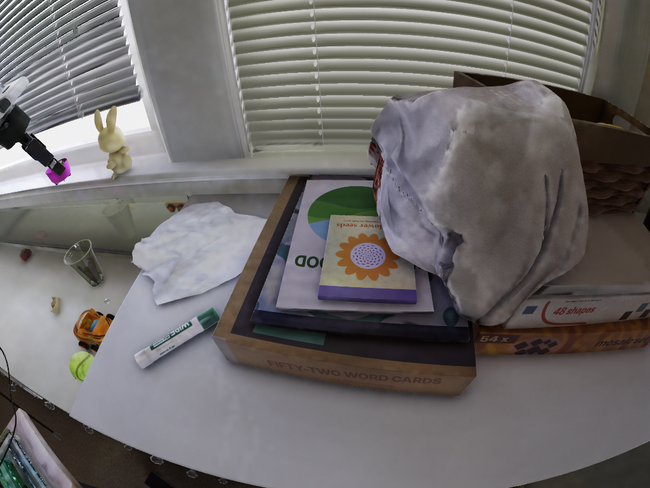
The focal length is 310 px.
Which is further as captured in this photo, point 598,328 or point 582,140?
point 598,328

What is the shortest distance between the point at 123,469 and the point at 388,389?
1.532m

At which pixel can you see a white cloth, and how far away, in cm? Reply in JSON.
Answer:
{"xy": [511, 166], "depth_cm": 18.8}

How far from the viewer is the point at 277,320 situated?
28.8 cm

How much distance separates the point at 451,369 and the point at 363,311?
98 millimetres

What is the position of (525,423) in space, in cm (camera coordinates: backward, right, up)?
(-23.4, 20.5, -18.3)

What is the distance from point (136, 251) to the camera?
0.407m

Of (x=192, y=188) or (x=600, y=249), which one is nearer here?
(x=600, y=249)

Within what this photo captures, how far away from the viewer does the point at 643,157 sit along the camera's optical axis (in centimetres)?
22.3

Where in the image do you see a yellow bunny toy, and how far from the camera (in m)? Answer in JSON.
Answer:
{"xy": [109, 136], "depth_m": 0.464}

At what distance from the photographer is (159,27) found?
35.2 centimetres

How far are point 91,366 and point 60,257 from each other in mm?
774

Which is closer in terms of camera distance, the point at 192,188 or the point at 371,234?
the point at 371,234

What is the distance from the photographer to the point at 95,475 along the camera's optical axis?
0.915 m

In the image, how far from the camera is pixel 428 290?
0.296m

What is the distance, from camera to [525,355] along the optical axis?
0.290m

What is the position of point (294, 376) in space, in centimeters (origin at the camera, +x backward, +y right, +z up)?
(-30.3, -3.2, -13.8)

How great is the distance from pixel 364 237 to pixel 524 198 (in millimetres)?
188

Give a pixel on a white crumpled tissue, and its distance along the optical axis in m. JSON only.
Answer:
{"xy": [172, 260], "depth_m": 0.419}

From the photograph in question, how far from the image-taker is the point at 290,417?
0.270m
